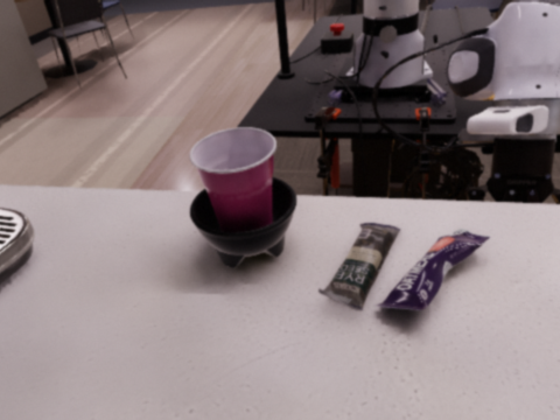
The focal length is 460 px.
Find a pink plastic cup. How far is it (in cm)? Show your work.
Position in the image: (240, 180)
Edges: (200, 179), (271, 179)
Apparent size = 271 - 200 = 71 px
Physical size ≈ 7.4 cm
Depth = focal length × physical size / apparent size = 460 × 7.4 / 71 = 47.9 cm
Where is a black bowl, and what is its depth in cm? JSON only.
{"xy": [272, 237], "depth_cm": 48.9}
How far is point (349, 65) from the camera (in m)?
1.125
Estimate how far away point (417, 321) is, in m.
0.429
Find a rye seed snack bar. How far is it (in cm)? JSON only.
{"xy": [372, 242], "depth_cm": 50.4}
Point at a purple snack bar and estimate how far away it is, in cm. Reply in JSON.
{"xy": [420, 292], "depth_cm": 42.1}
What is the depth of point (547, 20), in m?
0.573
